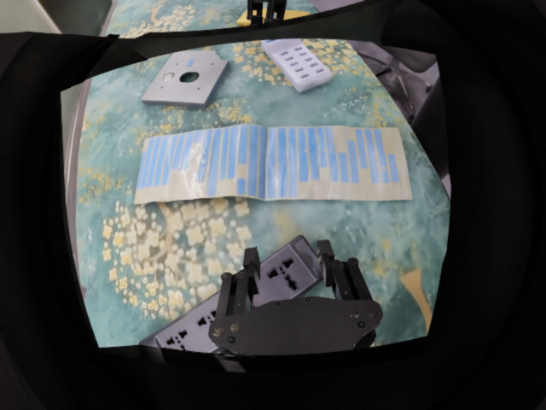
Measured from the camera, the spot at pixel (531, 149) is 0.4 inches away.
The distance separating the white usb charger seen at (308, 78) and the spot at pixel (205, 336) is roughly 14.0 inches.
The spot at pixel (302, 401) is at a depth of 0.6 inches.
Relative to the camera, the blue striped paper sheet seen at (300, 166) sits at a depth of 12.1 inches.
